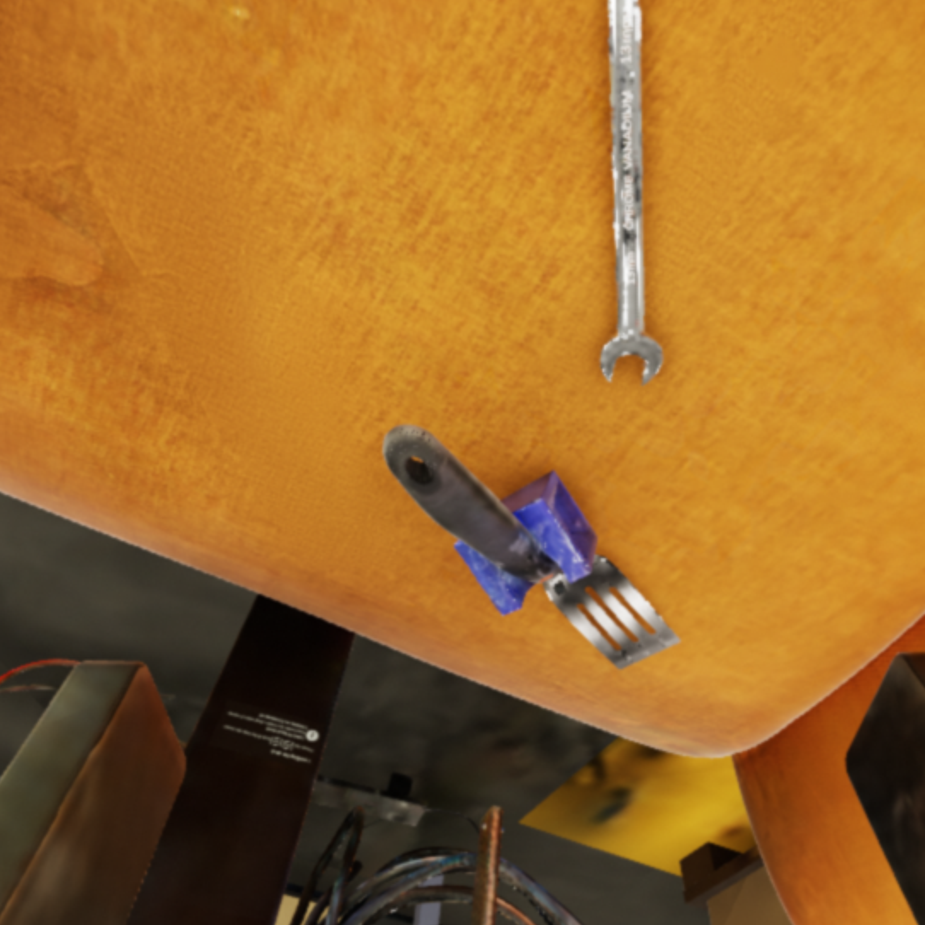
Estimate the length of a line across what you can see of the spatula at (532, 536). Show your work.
True size ~ 6.1 cm
Edges: (477, 580), (576, 503)
Size in the image = sqrt((576 - 477)**2 + (580 - 503)**2) = 125 px
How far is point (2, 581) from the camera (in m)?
1.018
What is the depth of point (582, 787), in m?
1.282
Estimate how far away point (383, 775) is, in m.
1.285
